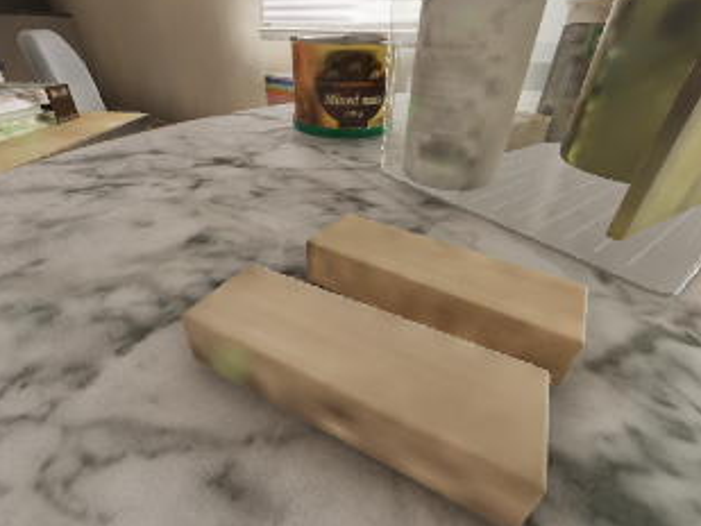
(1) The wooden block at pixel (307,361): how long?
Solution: Approx. 7.3 cm.
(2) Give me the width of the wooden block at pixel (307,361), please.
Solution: Approx. 2.9 cm.
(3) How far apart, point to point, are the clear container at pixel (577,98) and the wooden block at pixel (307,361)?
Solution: Approx. 11.7 cm.
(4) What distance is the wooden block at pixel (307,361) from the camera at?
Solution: Approx. 6.7 cm.
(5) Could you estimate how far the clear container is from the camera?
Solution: Approx. 11.0 cm.
